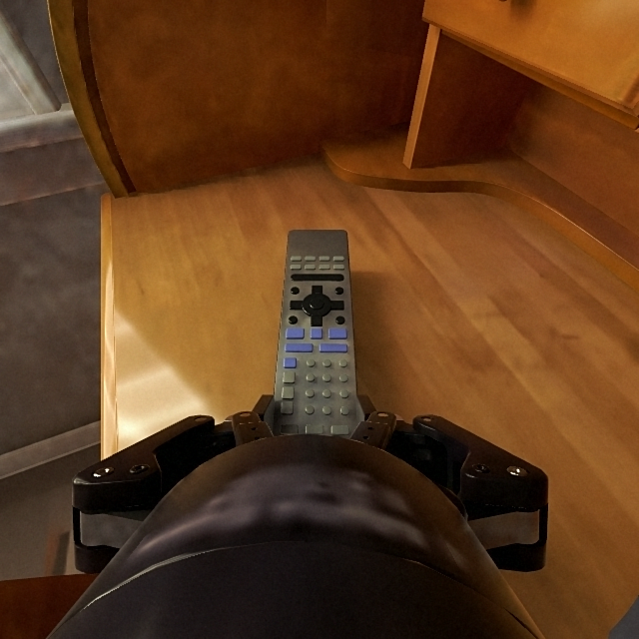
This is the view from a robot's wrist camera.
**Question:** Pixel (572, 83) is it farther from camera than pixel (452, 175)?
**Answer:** no

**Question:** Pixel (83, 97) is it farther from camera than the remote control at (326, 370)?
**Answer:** yes

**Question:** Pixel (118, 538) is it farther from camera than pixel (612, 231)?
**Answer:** no

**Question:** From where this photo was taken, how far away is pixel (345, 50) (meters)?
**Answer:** 0.369m

